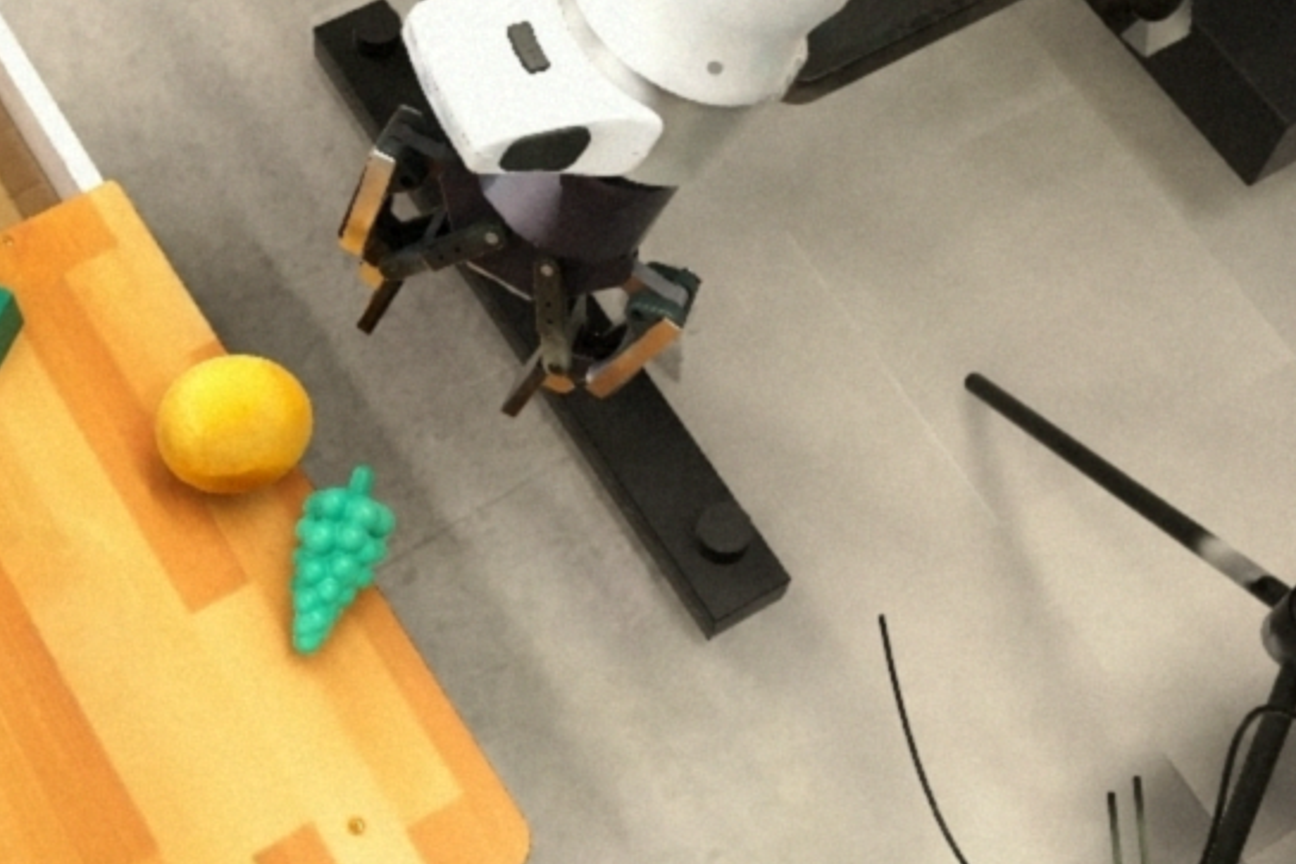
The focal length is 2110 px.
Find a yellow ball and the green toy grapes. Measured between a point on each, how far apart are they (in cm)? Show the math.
Yellow ball: at (244, 410), depth ≈ 92.2 cm
Green toy grapes: at (322, 558), depth ≈ 92.4 cm
Offset across the image ≈ 7.3 cm
Depth offset = 92.4 - 92.2 = 0.2 cm
Total distance = √(offset across the image² + depth offset²) = √(7.3² + 0.2²) = 7.3 cm
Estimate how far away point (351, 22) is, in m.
1.745
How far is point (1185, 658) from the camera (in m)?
1.580
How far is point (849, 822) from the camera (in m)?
1.505
